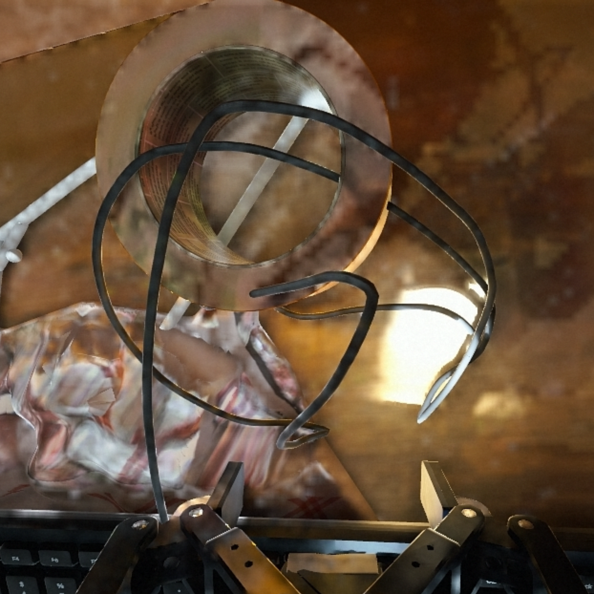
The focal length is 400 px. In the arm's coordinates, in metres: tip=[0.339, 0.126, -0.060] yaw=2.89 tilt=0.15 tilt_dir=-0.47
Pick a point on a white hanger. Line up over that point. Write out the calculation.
White hanger: at (8, 241)
Spot straight below the gripper: (334, 459)
Gap right in the image ≈ -0.179 m
Gap up in the image ≈ 0.114 m
Image right, in the arm's axes = (cos(yaw), sin(yaw)) = (cos(2.89), sin(2.89)) = (-0.969, 0.249)
Image up, in the arm's axes = (-sin(yaw), cos(yaw)) = (-0.249, -0.969)
Move = gap right × image right + gap up × image up = -0.179 × (-0.969, 0.249) + 0.114 × (-0.249, -0.969) = (0.145, -0.155) m
New position = tip + move = (0.339, 0.126) + (0.145, -0.155) = (0.484, -0.029) m
Distance to move = √(0.145² + (-0.155)²) = 0.212 m
Lined up already (within 0.02 m)? 0.212 ≥ 0.02, so no
